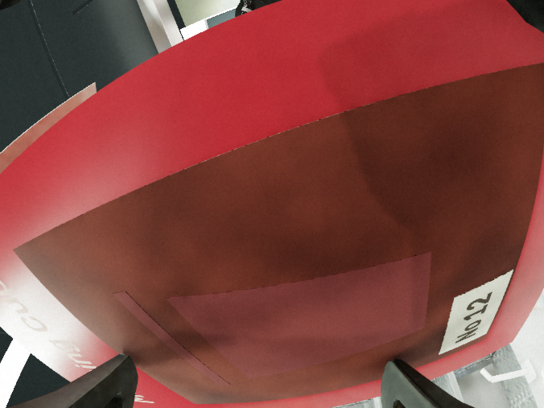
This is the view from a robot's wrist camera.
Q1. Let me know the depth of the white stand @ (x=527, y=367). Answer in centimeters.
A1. 52.9

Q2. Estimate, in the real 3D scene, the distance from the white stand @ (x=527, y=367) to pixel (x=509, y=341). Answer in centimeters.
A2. 96.0

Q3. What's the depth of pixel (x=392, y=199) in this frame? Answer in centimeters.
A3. 4.8

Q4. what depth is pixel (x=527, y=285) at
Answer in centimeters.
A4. 6.9

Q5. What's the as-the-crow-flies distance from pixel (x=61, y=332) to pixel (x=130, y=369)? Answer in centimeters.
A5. 3.4

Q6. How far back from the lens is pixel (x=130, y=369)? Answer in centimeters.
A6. 8.0

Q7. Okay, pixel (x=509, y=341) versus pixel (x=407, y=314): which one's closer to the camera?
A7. pixel (x=407, y=314)

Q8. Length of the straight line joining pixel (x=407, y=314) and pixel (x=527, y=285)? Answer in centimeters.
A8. 5.6

